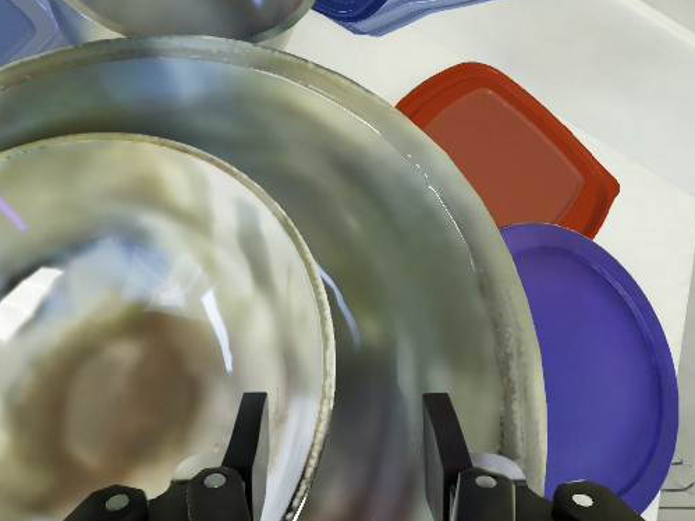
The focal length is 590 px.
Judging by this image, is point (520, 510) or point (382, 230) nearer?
point (520, 510)

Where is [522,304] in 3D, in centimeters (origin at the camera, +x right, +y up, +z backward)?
(5.7, -1.4, -19.2)

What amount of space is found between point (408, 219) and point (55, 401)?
0.183m

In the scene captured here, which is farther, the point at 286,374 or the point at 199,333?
the point at 199,333

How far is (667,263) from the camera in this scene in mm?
461

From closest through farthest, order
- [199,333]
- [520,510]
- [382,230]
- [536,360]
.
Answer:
[520,510], [536,360], [382,230], [199,333]

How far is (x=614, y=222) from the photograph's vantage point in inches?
18.16

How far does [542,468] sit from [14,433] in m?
0.221

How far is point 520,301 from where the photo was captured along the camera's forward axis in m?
0.192

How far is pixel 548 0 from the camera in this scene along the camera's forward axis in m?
0.408

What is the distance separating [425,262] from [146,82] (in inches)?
5.48

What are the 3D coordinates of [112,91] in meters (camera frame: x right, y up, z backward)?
(-0.100, 0.072, -0.243)

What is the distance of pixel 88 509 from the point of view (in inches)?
4.76

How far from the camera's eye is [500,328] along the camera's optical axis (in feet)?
0.620

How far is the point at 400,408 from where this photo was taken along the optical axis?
0.245 m

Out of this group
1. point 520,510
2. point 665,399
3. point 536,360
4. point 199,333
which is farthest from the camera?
point 665,399

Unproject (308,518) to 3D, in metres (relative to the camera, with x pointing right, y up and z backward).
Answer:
(-0.016, -0.105, -0.248)

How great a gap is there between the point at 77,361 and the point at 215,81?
0.147 meters

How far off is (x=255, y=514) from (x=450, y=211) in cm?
11.5

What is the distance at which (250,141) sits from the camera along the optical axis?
0.839ft

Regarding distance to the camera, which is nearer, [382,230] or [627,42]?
[382,230]

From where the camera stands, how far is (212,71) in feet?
0.779

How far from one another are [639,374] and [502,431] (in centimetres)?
26.0
